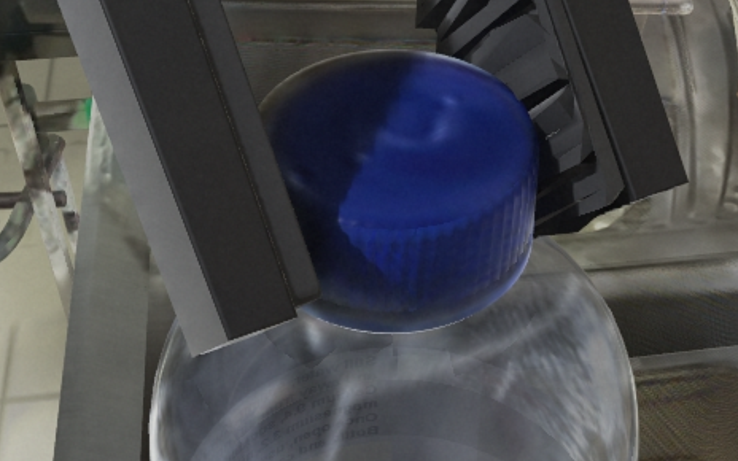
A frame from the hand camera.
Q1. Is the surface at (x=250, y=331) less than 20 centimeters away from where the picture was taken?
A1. yep

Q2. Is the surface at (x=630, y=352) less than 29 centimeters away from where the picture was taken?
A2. nope

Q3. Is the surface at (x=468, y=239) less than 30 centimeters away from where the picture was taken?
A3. yep

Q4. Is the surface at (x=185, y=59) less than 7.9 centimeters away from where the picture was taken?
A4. nope

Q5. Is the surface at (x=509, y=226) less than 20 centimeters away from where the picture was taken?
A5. yep

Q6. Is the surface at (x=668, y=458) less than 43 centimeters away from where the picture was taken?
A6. nope

